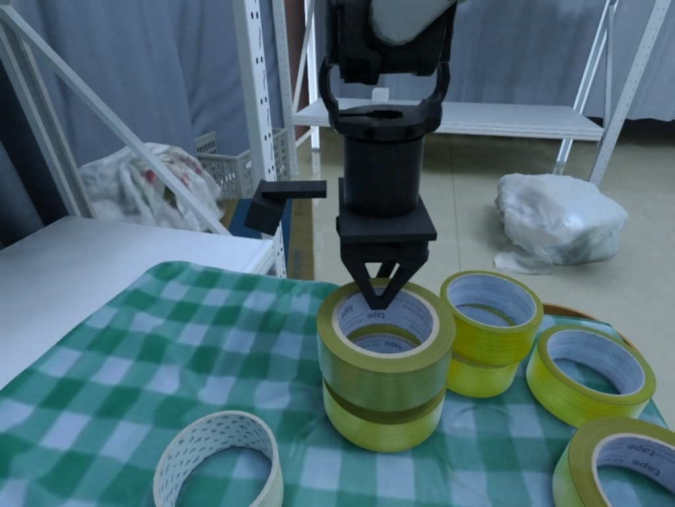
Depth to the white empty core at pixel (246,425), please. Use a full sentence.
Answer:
The distance between the lens and the white empty core at pixel (246,425) is 29.3 cm.
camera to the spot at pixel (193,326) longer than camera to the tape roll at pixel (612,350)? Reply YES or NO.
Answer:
YES
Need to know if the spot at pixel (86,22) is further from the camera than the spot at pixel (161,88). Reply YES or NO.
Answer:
NO
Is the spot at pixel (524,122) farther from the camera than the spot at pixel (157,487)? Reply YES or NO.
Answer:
YES
